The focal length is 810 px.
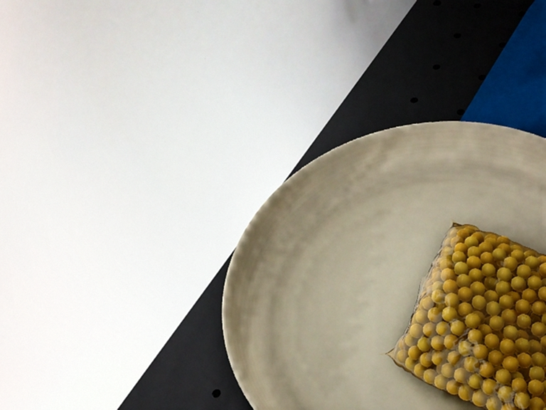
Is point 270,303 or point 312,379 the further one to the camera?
point 270,303

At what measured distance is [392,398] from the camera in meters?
0.363

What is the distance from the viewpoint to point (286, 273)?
0.418m

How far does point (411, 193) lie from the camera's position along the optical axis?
43.3 cm

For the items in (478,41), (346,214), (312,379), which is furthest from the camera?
(478,41)

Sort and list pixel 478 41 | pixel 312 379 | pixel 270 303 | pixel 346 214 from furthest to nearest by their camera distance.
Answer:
pixel 478 41
pixel 346 214
pixel 270 303
pixel 312 379

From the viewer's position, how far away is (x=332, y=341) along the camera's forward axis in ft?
1.275

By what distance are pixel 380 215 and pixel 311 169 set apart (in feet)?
0.145

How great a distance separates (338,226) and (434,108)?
0.101 meters

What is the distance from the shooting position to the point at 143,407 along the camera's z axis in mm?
396

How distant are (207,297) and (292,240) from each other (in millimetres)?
54

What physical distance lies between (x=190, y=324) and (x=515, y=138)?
19.3cm

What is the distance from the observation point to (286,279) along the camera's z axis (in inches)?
16.39

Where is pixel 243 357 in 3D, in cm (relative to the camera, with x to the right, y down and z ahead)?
(-1.4, 7.1, 37.6)

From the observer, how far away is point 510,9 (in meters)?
0.512

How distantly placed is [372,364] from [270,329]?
5.4cm

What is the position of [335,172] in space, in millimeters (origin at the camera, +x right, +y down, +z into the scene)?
(34, -17, 437)

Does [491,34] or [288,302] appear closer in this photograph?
[288,302]

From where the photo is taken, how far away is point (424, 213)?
0.423 m

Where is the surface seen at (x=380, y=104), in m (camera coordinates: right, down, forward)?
(0.065, -0.060, 0.487)

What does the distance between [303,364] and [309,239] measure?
0.073 metres

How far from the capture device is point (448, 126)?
1.399 feet

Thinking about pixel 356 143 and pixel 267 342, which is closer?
pixel 267 342
